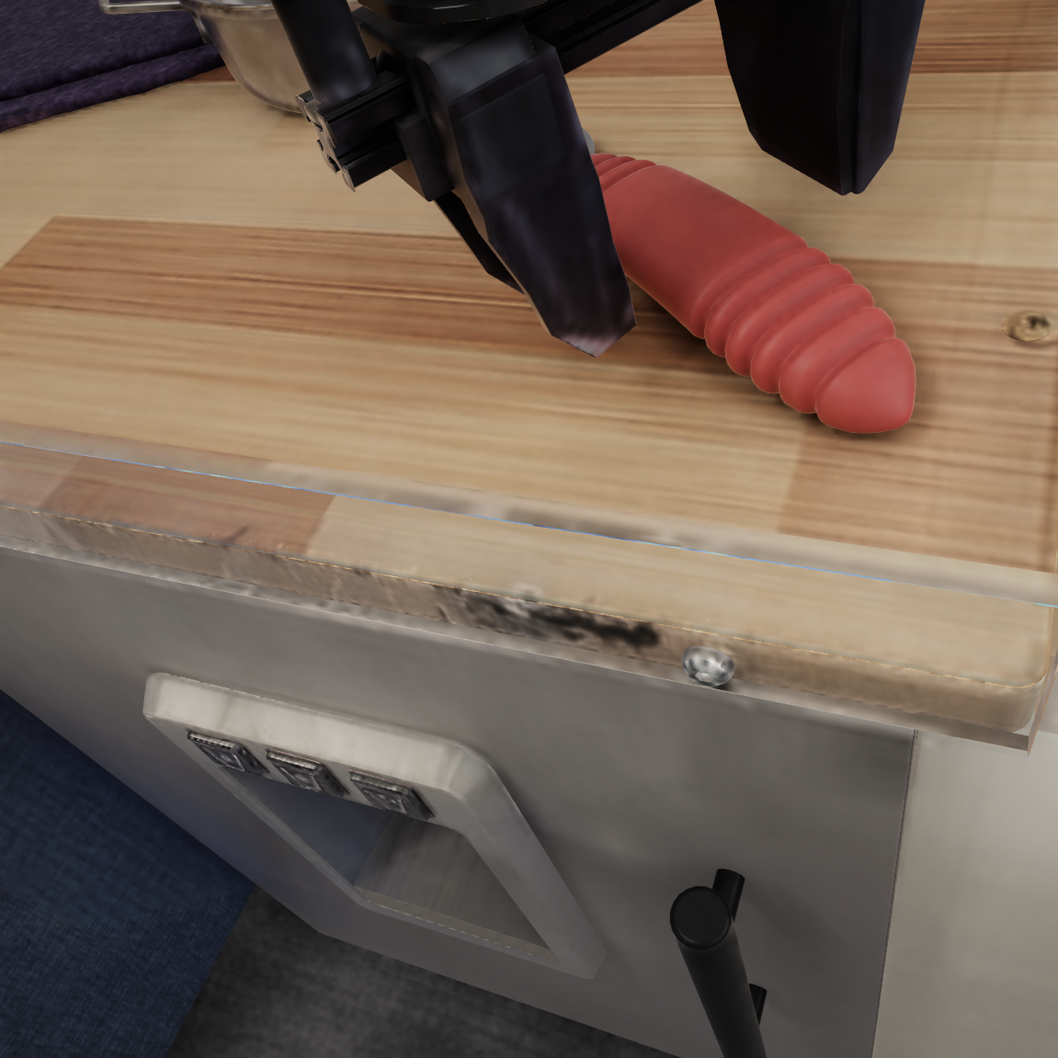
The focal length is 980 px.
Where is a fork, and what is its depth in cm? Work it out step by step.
Position in the image: (732, 279)
Edges: (701, 338), (780, 224)
Size in pixels = √((780 - 701)² + (338 - 224)²) = 139 px
Physical size ≈ 2.2 cm
Depth = focal length × physical size / size in pixels = 980 × 2.2 / 139 = 15.5 cm
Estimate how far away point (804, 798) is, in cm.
21.4
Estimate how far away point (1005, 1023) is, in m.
0.37
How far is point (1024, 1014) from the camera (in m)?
0.35
